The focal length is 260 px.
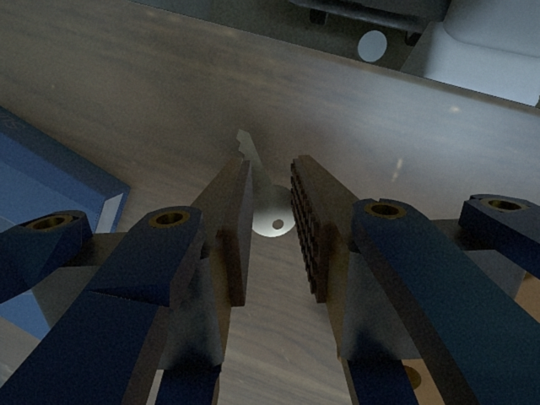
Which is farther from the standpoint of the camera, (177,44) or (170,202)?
(170,202)

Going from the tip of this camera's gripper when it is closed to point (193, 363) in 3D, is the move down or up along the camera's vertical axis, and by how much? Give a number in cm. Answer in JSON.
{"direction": "down", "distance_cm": 3.4}

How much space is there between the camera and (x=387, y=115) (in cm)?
13.1

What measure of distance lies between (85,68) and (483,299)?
20.2cm

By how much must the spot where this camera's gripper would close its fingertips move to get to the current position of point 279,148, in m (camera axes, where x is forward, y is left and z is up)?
(0.048, -0.005, 0.024)

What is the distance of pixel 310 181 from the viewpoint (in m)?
0.07

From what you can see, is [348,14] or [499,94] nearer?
[499,94]

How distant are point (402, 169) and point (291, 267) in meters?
0.09

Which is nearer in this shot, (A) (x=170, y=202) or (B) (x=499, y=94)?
(A) (x=170, y=202)

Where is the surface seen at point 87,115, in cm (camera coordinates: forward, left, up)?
(16.5, 11.4, 5.4)

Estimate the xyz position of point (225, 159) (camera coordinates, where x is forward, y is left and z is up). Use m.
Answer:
(0.156, 0.026, 0.026)

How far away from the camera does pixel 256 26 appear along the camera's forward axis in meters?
0.89

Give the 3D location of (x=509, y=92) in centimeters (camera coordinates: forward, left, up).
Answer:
(45.0, -40.8, 18.8)

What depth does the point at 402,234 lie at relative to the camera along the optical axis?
34 mm

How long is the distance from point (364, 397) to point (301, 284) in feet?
0.45

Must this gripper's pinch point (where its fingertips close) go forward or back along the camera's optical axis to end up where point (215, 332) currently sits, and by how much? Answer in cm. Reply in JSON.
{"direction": "back", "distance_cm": 5.7}

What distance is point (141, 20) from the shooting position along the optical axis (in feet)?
0.46

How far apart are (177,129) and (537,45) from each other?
59.7 centimetres

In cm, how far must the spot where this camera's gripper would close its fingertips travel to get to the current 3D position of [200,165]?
7.6

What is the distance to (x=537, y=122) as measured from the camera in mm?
120

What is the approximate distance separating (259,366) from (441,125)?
0.686 feet

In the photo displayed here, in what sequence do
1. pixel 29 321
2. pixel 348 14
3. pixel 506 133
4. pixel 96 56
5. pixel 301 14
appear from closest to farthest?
pixel 506 133 → pixel 96 56 → pixel 29 321 → pixel 348 14 → pixel 301 14

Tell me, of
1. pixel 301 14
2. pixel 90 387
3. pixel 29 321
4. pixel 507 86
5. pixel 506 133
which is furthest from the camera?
pixel 301 14

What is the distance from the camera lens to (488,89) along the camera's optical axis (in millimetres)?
454

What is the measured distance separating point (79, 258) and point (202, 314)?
20mm

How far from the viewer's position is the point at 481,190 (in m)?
0.13

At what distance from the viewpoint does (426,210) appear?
0.14 meters
